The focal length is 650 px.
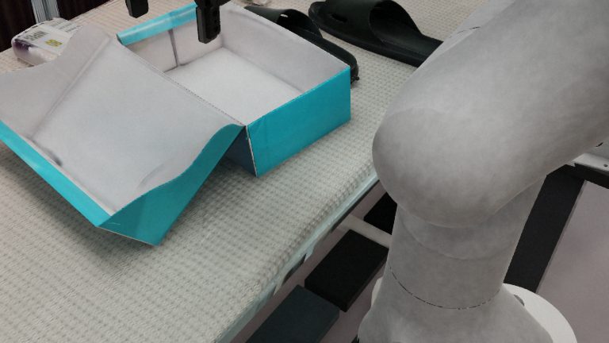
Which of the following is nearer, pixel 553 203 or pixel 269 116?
pixel 269 116

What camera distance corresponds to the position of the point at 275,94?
108.8cm

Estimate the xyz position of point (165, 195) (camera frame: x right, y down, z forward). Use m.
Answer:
(-0.170, 0.030, 0.794)

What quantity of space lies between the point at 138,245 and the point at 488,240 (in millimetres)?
467

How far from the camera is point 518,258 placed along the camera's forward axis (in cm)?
113.8

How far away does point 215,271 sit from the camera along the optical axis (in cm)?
80.0

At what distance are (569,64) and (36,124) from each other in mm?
807

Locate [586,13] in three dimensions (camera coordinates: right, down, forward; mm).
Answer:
(162, -91, 374)

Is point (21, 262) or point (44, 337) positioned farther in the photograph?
point (21, 262)

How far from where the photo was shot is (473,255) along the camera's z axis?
536 mm

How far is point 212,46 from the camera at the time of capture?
1.175 metres

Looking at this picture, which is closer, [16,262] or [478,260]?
[478,260]

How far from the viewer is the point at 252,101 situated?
107.0 centimetres

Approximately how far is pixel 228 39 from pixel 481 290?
2.466 feet

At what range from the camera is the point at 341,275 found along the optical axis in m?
1.681

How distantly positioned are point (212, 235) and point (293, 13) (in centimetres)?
50.7

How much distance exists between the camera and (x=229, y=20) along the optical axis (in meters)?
1.147
